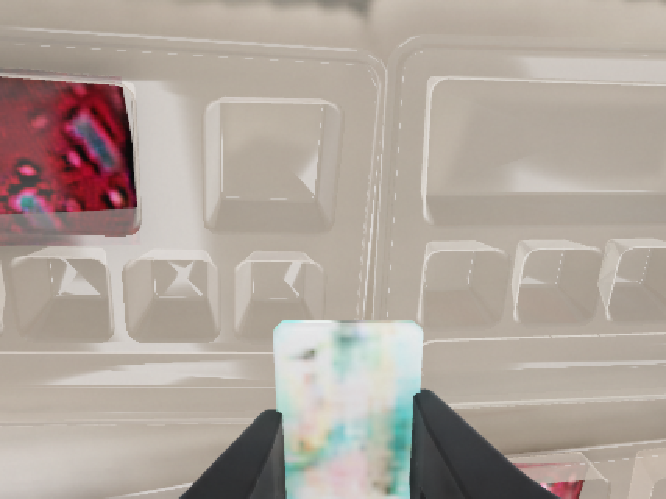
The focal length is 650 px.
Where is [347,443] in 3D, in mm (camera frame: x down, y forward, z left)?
(29, 96, -2)

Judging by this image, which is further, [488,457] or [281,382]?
[281,382]

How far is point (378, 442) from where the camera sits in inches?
3.77

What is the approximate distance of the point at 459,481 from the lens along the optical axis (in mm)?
62

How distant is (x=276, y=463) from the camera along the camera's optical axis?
0.09m

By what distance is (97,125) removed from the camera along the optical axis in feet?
0.50

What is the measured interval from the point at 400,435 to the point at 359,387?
0.01 meters

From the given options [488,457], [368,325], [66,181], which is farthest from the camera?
[66,181]

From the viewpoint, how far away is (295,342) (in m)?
0.09

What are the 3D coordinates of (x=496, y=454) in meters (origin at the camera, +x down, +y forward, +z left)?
(0.022, 0.069, -0.017)

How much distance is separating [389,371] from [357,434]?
1.2 centimetres

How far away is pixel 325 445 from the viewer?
0.315ft

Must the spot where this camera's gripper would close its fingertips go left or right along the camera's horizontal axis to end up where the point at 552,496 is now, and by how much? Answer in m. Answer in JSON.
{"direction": "right", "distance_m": 0.018}

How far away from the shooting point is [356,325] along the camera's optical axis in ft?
0.29

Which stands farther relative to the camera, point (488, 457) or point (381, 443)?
point (381, 443)

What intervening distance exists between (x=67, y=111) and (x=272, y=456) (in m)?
0.10

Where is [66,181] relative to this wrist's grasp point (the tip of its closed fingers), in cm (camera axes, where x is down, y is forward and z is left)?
(-4.4, 5.8, 6.6)

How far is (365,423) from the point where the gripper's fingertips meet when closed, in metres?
0.006

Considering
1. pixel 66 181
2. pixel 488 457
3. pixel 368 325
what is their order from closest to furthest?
pixel 488 457 < pixel 368 325 < pixel 66 181

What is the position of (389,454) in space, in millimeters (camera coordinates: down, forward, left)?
(31, 97, -8)

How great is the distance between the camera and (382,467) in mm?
98

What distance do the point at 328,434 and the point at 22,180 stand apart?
0.340ft

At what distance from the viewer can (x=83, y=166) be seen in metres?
0.16

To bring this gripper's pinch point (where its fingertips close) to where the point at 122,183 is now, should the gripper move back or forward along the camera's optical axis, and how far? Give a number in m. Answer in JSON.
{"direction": "forward", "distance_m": 0.063}

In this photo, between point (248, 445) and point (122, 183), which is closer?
point (248, 445)

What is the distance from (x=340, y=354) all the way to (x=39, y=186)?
0.10m

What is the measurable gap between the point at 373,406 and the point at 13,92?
0.351ft
